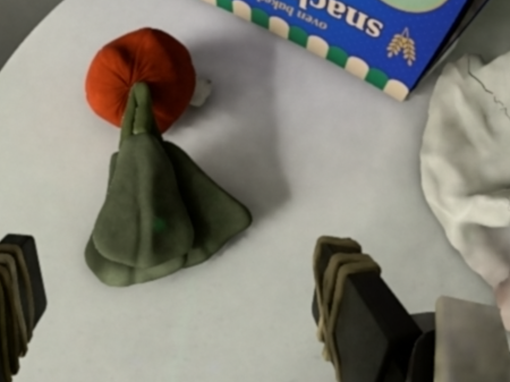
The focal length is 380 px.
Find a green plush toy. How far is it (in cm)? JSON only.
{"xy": [150, 237], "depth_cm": 21.1}
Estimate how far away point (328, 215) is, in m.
0.255
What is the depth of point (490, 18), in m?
0.347
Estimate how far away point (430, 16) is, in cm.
20.7
